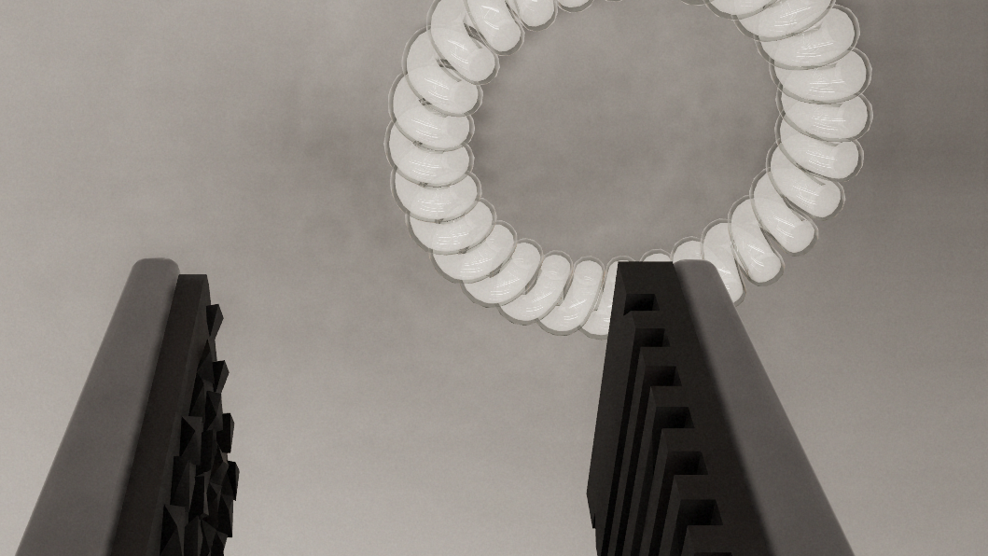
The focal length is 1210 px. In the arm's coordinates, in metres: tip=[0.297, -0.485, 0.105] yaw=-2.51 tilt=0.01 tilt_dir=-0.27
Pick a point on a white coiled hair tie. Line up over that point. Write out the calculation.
White coiled hair tie: at (828, 131)
Where the gripper would land: (415, 128)
Error right in the picture ≈ 0.042 m
Error up in the picture ≈ 0.003 m
Picture right, in the arm's axes = (cos(yaw), sin(yaw)) = (cos(-2.51), sin(-2.51)) = (-0.807, -0.590)
Picture up, in the arm's axes = (-sin(yaw), cos(yaw)) = (0.590, -0.807)
Move = error right × picture right + error up × picture up = 0.042 × (-0.807, -0.590) + 0.003 × (0.590, -0.807) = (-0.032, -0.027) m
New position = tip + move = (0.297, -0.485) + (-0.032, -0.027) = (0.265, -0.512) m
Length of the move = √((-0.032)² + (-0.027)²) = 0.042 m
Lined up before moving (within 0.02 m)? 0.042 ≥ 0.02, so no
